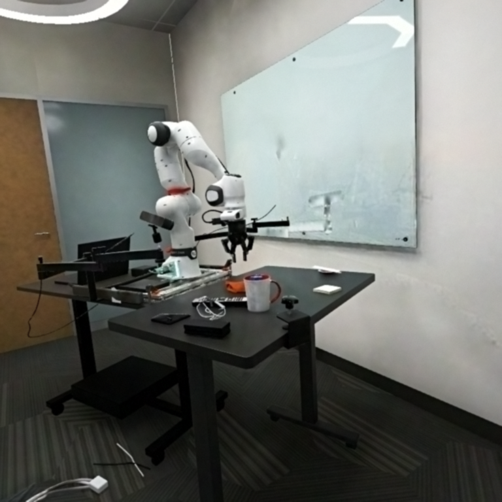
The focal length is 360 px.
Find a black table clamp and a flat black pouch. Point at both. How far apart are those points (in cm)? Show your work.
Black table clamp: pixel (295, 327), depth ≈ 99.2 cm
Flat black pouch: pixel (169, 317), depth ≈ 113.6 cm
Gap in the image plane ≈ 38.1 cm
Depth gap = 113.6 - 99.2 = 14.4 cm
Distance = √(gap in the image plane² + depth gap²) = √(38.1² + 14.4²) = 40.7 cm
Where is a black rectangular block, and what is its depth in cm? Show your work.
Location: (197, 325)
Edge pixels: (183, 326), (230, 330)
Apparent size = √((230 - 183)² + (330 - 326)²) = 47 px
Real size ≈ 13.6 cm
Distance from the camera = focal length · real size / apparent size = 360 · 13.6 / 47 = 104.2 cm
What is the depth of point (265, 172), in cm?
277.4
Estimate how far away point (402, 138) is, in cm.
179.3
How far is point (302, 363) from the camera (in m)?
1.781
